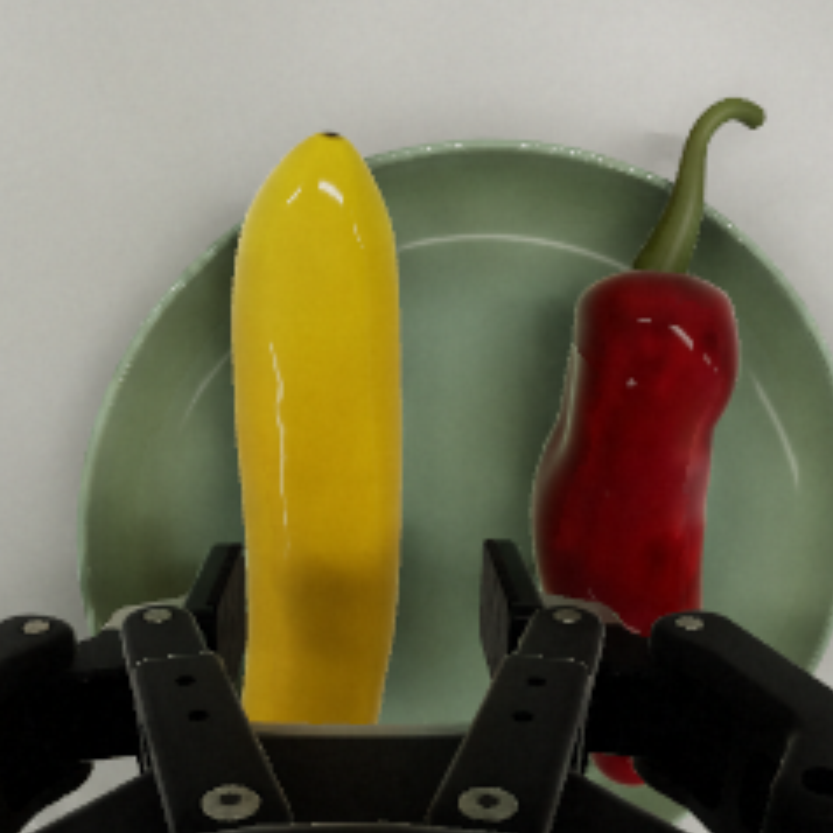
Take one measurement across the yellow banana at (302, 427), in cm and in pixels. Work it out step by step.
Physical size ≈ 3.6 cm
Opposite edges: (234, 430), (402, 425)
Size in the image = √((402 - 234)² + (430 - 425)²) = 168 px
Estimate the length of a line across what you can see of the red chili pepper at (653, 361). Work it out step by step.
Physical size ≈ 3.7 cm
Opposite edges: (570, 348), (737, 374)
Size in the image = √((737 - 570)² + (374 - 348)²) = 169 px
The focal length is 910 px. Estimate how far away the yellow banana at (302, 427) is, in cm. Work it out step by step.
Depth = focal length · physical size / size in the image = 910 · 3.6 / 168 = 19.5 cm
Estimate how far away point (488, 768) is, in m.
0.09
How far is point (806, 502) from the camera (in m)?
0.22
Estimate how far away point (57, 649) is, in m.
0.13
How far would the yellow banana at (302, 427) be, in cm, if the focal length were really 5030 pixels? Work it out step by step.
Depth = focal length · physical size / size in the image = 5030 · 3.6 / 168 = 107.8 cm
